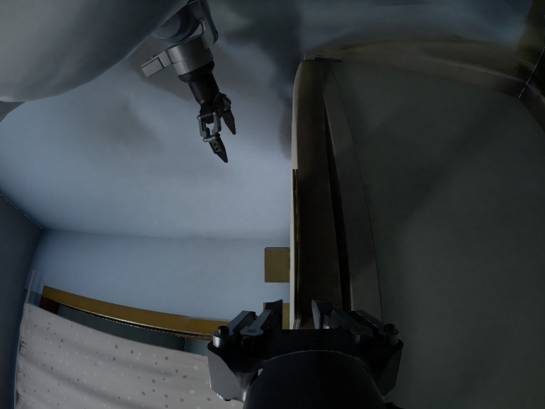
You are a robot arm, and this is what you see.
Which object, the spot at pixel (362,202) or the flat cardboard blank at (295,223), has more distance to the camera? The spot at pixel (362,202).
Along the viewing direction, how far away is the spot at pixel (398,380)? 209 mm.
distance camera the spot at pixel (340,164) 353 mm.
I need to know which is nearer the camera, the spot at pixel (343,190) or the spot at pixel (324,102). The spot at pixel (343,190).
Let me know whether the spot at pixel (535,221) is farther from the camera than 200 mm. Yes.
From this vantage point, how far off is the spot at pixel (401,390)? 202 mm.
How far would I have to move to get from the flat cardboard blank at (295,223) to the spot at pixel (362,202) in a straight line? 113 mm.
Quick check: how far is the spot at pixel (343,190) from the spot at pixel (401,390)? 257 mm.
